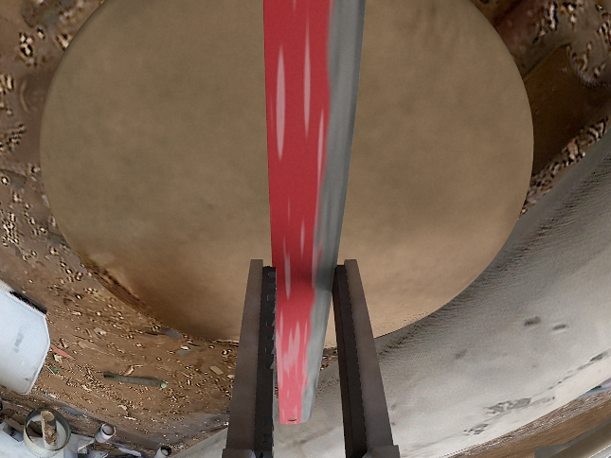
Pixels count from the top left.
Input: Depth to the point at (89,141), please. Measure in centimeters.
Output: 9.3 centimeters.
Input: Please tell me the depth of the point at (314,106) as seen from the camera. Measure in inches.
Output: Close to 2.8 inches.
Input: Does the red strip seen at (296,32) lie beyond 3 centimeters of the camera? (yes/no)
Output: Yes.
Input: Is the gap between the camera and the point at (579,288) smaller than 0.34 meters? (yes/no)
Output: Yes.
